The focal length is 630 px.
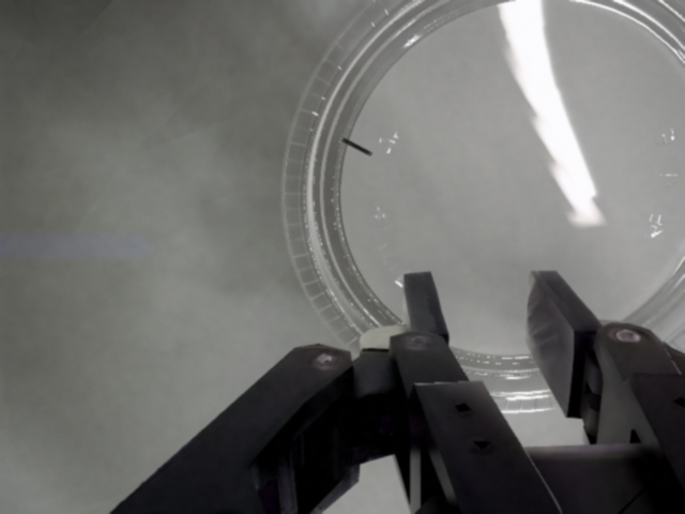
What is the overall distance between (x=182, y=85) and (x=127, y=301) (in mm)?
64

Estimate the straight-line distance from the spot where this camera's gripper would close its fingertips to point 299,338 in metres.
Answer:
0.05

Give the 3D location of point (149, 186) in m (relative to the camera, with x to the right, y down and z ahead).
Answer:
(-0.052, -0.019, 0.170)

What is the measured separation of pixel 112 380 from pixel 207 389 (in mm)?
29

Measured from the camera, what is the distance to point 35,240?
6.95 inches

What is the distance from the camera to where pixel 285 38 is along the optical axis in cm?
15.5

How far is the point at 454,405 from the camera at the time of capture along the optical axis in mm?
95

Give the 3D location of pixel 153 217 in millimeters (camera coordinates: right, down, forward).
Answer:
(-52, -11, 173)

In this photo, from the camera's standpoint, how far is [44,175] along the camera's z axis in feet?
0.56

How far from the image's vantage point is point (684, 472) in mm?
80

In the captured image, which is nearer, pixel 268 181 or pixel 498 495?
pixel 498 495

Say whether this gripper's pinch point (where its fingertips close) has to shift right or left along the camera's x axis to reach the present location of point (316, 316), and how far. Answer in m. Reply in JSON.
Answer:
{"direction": "left", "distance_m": 0.043}

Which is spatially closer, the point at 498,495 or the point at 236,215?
the point at 498,495

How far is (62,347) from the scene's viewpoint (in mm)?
189

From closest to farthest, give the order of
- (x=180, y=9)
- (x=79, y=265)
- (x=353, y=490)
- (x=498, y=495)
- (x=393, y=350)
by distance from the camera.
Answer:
(x=498, y=495)
(x=393, y=350)
(x=180, y=9)
(x=79, y=265)
(x=353, y=490)

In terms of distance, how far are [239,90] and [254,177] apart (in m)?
0.02

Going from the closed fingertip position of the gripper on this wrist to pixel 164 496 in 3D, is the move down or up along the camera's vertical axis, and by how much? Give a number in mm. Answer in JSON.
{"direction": "down", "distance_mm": 19}

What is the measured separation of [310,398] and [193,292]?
8.3 centimetres

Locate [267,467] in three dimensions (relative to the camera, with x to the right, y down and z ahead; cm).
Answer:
(-1.2, 3.2, 9.7)

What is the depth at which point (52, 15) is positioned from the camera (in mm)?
155

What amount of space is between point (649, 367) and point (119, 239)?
0.14 metres

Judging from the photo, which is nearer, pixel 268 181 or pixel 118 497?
pixel 268 181

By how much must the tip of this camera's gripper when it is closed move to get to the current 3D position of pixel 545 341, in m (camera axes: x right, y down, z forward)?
(0.013, 0.007, -0.021)

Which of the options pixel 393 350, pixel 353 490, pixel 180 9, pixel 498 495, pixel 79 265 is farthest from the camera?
pixel 353 490

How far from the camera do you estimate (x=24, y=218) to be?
0.17 meters

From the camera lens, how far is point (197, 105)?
0.530ft

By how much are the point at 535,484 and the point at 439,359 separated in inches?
1.56
